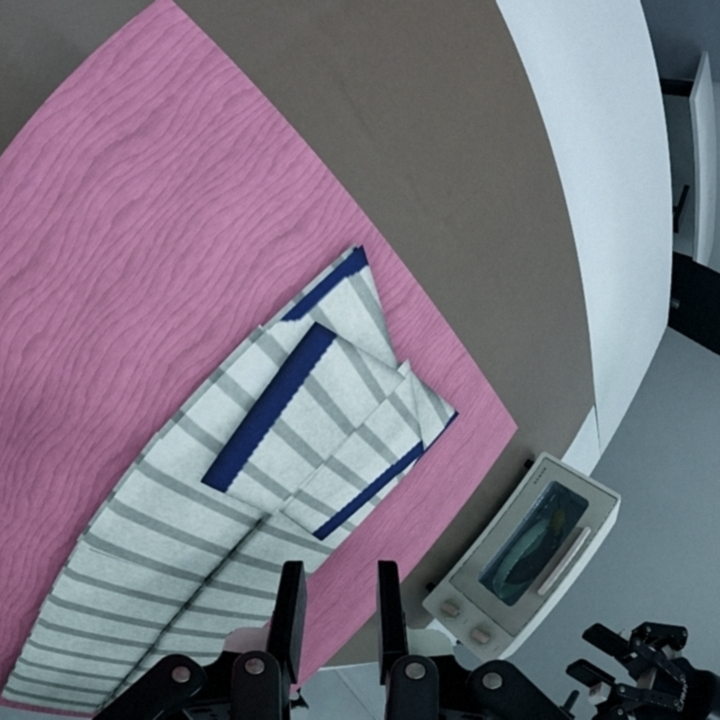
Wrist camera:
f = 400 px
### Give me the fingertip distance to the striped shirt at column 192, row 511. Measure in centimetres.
around 10.0 centimetres

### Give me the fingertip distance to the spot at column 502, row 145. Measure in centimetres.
around 42.1 centimetres

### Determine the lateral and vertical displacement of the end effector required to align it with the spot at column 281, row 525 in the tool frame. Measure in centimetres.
3.9 centimetres to the left; 5.4 centimetres down

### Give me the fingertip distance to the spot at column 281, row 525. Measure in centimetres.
around 11.1 centimetres

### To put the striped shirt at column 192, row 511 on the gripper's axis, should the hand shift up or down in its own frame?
down

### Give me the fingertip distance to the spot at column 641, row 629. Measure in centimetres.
around 29.6 centimetres

